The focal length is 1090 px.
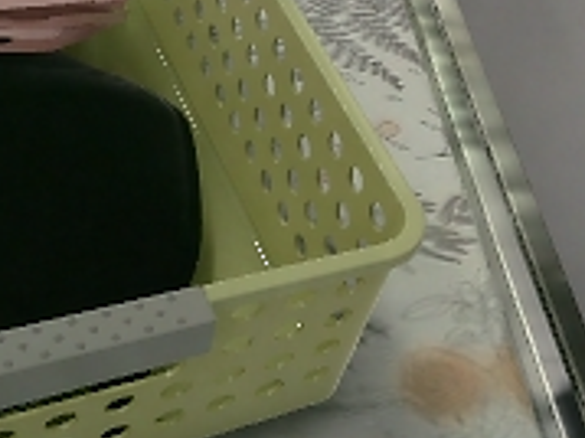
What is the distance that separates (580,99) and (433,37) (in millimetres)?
87

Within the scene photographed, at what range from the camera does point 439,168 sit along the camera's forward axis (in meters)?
0.437

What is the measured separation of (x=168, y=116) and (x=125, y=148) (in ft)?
0.121

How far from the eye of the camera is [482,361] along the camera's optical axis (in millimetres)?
376

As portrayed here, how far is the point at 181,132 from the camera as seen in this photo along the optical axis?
1.318 feet

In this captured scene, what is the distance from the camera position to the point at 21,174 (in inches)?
13.37

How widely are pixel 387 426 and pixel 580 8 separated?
21.3 centimetres

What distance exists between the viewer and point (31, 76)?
0.368 m

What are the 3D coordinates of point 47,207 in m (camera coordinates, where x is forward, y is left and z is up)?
(0.337, 0.070, 0.004)

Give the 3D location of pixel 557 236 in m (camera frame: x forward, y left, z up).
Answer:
(0.482, -0.119, -0.009)

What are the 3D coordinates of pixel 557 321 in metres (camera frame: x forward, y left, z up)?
(0.452, -0.111, -0.044)

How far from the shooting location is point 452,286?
0.396 meters

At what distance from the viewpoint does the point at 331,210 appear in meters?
0.340

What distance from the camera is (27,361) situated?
25.0 centimetres

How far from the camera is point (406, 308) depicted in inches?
15.20
